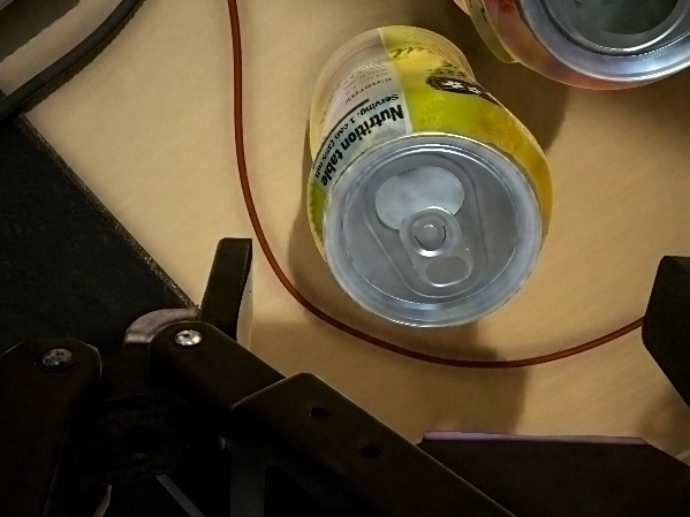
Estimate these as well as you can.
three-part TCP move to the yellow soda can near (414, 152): Left 0.6 centimetres; up 2.0 centimetres; forward 1.7 centimetres.
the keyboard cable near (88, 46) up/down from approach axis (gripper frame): Up 2.4 centimetres.
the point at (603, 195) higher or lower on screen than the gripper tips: Higher.
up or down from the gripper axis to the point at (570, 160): Down.
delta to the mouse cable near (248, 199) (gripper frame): Left 5.6 centimetres; down 3.8 centimetres; forward 13.0 centimetres.
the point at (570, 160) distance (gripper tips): 15.2 centimetres.
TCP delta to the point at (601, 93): Right 8.1 centimetres; up 0.5 centimetres; forward 13.1 centimetres.
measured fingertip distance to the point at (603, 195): 16.2 centimetres.
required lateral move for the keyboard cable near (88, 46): Left.
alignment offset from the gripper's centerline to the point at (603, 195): Right 8.8 centimetres; down 3.7 centimetres.
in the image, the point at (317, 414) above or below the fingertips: Below.
